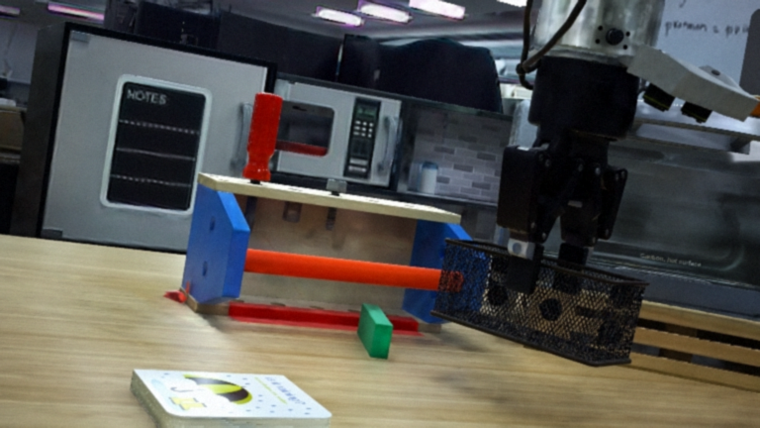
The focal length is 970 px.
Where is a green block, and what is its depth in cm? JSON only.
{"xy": [368, 331], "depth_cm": 83.1}
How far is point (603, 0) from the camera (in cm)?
67.2
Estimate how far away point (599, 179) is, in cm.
72.5
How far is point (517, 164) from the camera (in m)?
0.67
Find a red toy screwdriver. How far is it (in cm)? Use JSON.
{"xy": [256, 167], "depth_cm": 88.0}
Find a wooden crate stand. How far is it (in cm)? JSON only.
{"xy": [660, 326], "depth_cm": 120.7}
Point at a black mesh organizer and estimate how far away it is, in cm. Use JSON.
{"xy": [625, 291], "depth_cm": 68.2}
